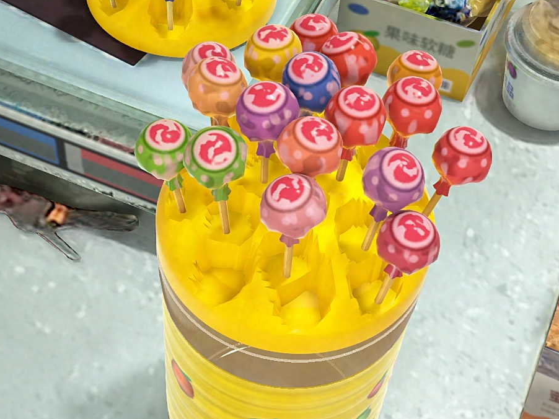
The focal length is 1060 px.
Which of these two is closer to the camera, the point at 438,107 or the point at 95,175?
the point at 438,107

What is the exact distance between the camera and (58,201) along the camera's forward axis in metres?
0.792

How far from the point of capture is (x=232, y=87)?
0.444 metres

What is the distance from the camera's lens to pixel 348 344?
485mm

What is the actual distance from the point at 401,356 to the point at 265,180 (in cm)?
29.9

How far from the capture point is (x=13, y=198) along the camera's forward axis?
0.776 m

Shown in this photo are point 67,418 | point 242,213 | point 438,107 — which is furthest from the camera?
point 67,418

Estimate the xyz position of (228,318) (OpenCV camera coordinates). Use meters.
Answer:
(-0.023, 0.049, 0.473)

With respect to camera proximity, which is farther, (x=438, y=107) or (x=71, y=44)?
(x=71, y=44)

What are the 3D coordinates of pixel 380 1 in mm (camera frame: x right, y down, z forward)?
(79, -164, 833)

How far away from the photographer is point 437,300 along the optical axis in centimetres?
76.1

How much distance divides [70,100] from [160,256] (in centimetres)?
26.9

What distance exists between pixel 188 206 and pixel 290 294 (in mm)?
67

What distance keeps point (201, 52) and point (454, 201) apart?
0.387m

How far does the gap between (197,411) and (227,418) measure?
0.085ft

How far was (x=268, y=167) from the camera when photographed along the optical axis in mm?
479

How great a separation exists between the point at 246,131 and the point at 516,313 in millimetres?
393

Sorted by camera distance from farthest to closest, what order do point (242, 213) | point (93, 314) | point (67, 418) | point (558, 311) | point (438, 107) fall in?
point (558, 311) > point (93, 314) > point (67, 418) > point (242, 213) > point (438, 107)

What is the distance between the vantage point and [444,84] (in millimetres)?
872

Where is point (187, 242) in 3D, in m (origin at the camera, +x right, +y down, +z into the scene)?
(-0.042, 0.015, 0.479)

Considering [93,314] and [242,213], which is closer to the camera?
[242,213]

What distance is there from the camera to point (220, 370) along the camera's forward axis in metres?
0.518

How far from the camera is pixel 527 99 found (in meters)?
0.842
